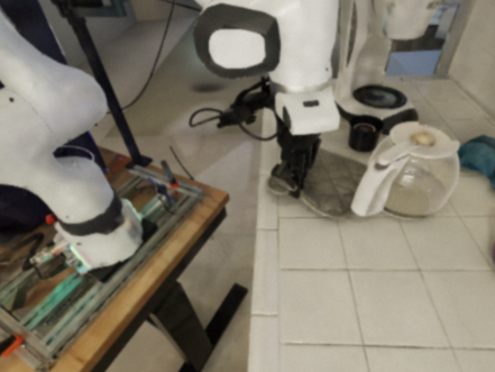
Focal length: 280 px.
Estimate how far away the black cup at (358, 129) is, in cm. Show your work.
Physical size ≈ 9.2 cm
Endpoints: (354, 150), (362, 114)
Size in the image = sqrt((362 - 354)^2 + (150 - 114)^2) = 37 px
Depth = focal length * physical size / size in the image = 280 * 9.2 / 37 = 69.6 cm
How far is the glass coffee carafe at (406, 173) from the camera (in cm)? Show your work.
Physical size ≈ 17.4 cm
Endpoints: (403, 219), (410, 121)
Size in the image = sqrt((410 - 403)^2 + (219 - 121)^2) = 98 px
Depth = focal length * physical size / size in the image = 280 * 17.4 / 98 = 49.7 cm
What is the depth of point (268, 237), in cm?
51.5
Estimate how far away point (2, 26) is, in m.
0.384
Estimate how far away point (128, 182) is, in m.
0.856
